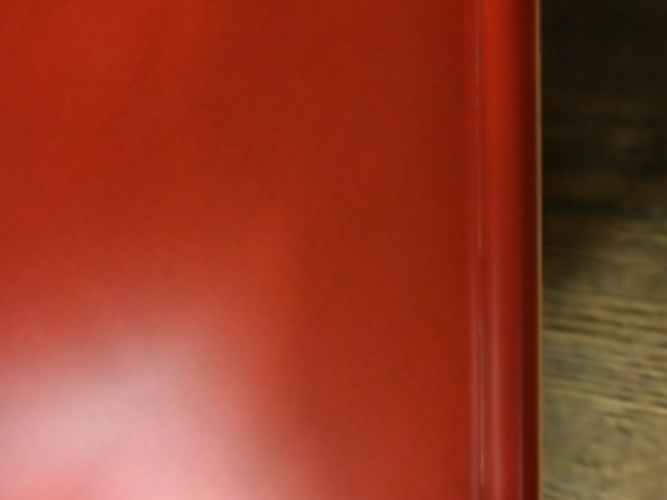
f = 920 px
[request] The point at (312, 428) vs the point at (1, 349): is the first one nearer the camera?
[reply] yes
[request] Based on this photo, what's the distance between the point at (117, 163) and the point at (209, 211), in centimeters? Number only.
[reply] 2.2
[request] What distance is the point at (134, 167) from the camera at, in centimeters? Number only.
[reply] 15.4
